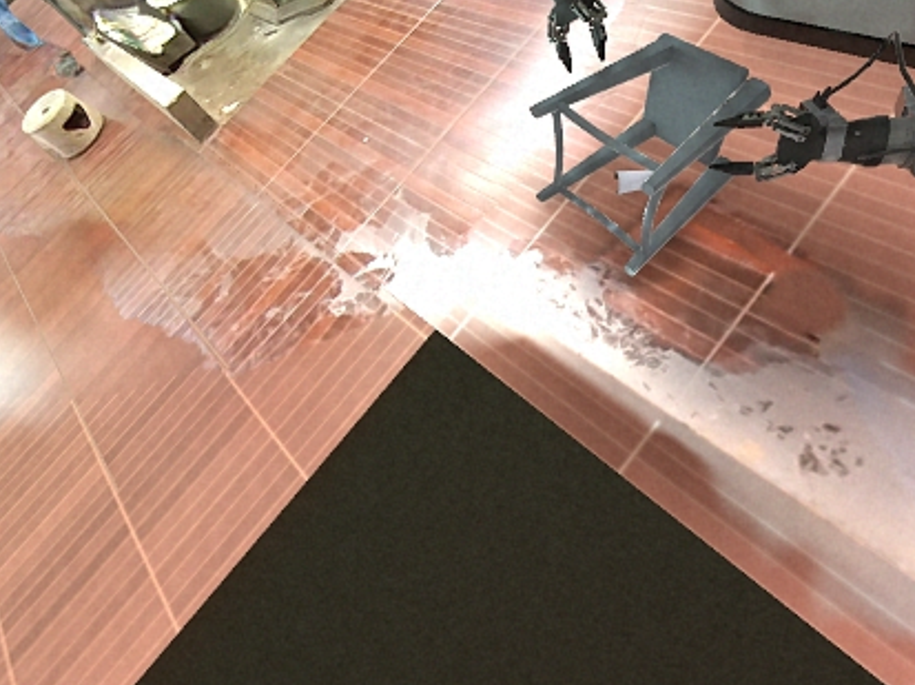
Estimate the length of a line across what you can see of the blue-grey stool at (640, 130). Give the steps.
Actual size ≈ 34.9 cm
Edge pixels: (587, 76), (709, 199)
Apparent size = √((709 − 587)² + (199 − 76)²) = 173 px
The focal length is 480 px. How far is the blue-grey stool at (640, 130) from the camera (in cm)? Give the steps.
Distance = focal length × actual size ÷ apparent size = 480 × 34.9 ÷ 173 = 96.8 cm
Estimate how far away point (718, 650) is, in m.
0.702
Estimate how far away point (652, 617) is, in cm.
74.4
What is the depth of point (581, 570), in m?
0.801
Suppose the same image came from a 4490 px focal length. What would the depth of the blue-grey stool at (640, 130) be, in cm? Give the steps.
Distance = focal length × actual size ÷ apparent size = 4490 × 34.9 ÷ 173 = 905.8 cm
